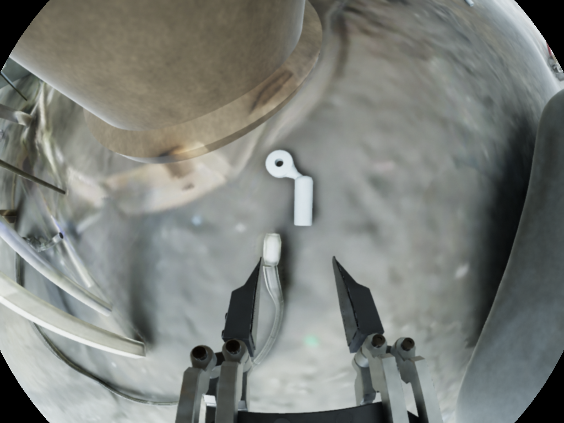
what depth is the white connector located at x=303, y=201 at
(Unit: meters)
0.168 meters
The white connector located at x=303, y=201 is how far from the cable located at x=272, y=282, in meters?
0.068 meters
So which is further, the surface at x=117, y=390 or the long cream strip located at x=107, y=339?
The surface at x=117, y=390
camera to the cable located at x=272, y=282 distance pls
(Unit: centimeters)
16.5 centimeters
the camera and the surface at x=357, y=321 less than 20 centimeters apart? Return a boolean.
True
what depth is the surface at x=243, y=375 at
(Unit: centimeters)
7.4 centimeters
